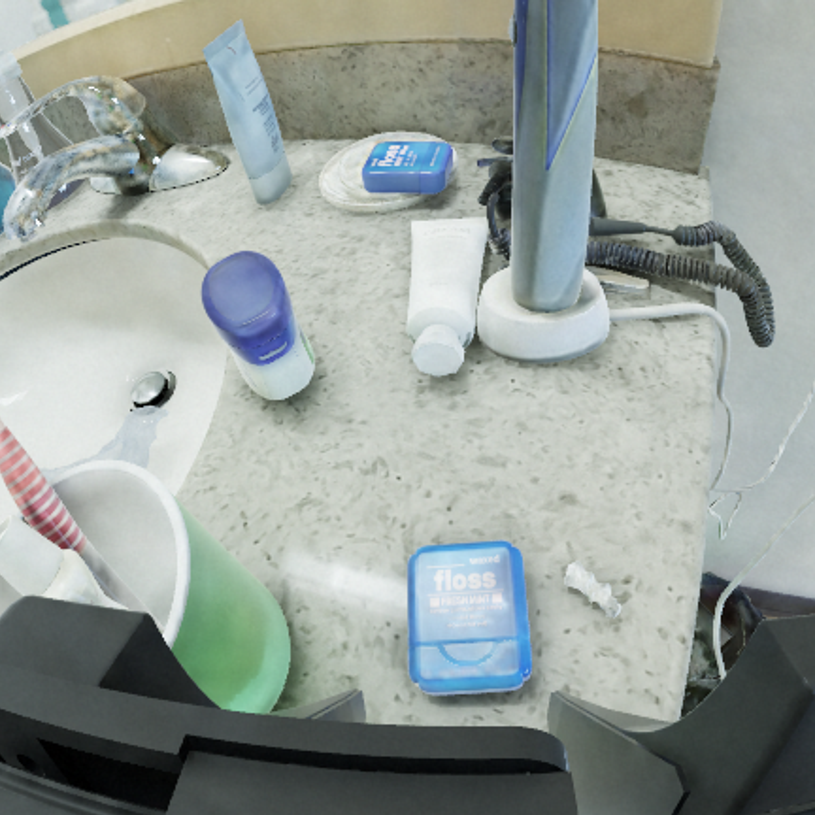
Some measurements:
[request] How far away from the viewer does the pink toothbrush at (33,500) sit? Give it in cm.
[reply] Roughly 12.5 cm.
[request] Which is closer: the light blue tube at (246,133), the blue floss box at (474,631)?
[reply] The blue floss box.
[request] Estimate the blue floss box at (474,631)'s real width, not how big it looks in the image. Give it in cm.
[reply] Roughly 4.0 cm.
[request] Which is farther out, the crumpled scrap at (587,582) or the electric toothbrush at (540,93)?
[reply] The crumpled scrap.
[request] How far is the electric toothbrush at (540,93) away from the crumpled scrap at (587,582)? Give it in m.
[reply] Roughly 0.165 m.
